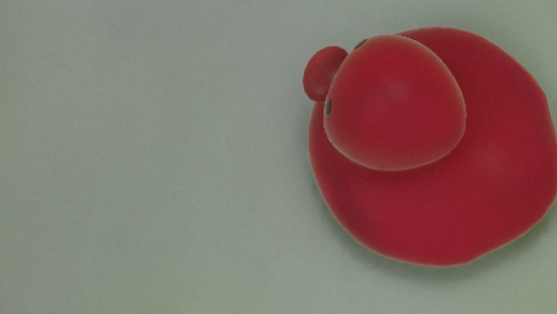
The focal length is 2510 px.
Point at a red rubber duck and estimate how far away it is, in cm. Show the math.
Position in the image: (417, 100)
Endpoints: (312, 171), (553, 123)
Size in pixels = sqrt((553 - 312)**2 + (171 - 123)**2) = 246 px
Physical size ~ 5.0 cm
Distance from the camera = focal length * physical size / size in pixels = 2510 * 5.0 / 246 = 51.0 cm
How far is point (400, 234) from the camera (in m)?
0.50
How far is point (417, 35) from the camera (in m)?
0.51
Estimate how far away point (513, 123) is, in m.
0.50
